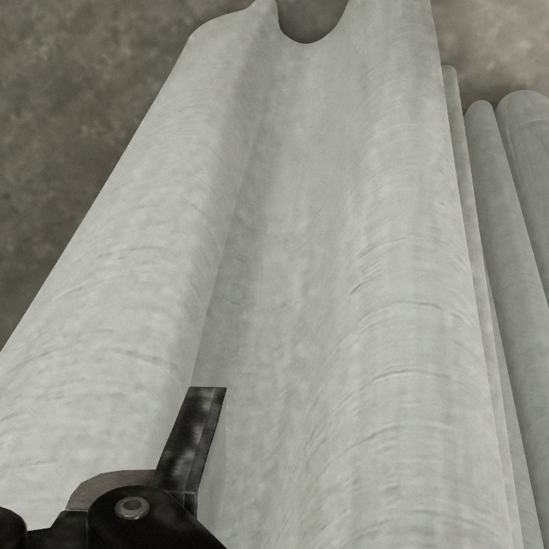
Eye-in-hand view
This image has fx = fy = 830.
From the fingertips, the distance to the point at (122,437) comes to 8.0in.
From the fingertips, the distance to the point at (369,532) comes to 4.9in.
